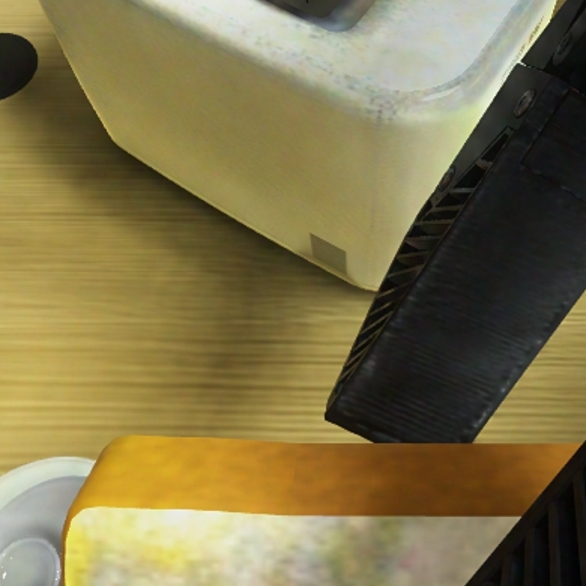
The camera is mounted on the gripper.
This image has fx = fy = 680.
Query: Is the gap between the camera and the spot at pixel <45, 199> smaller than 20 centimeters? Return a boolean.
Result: False
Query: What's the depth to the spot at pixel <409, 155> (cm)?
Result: Approximately 24.1 centimeters
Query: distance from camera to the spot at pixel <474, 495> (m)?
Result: Approximately 0.091 meters
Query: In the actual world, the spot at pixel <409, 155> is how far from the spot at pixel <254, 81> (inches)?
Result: Approximately 2.5 inches
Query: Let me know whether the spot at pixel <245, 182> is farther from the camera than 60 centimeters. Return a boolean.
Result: False
